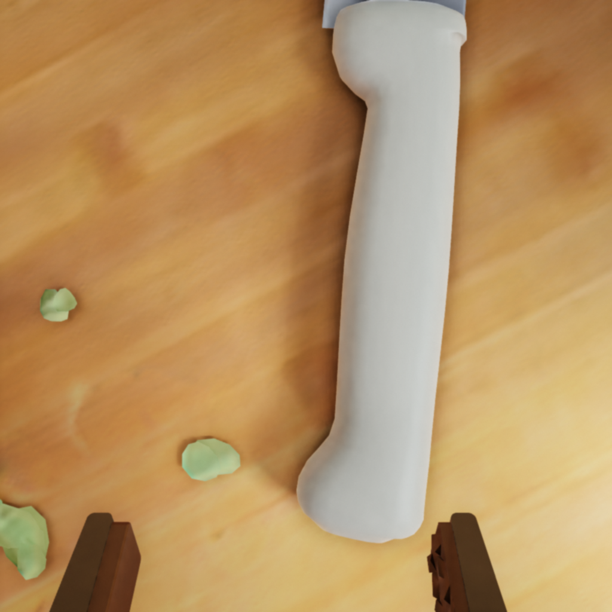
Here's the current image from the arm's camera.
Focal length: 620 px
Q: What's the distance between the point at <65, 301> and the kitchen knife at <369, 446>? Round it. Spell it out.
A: nine centimetres
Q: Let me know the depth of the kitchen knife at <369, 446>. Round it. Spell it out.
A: fourteen centimetres
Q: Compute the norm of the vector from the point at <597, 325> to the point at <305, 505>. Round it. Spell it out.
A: nine centimetres
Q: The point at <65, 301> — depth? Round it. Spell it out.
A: seventeen centimetres
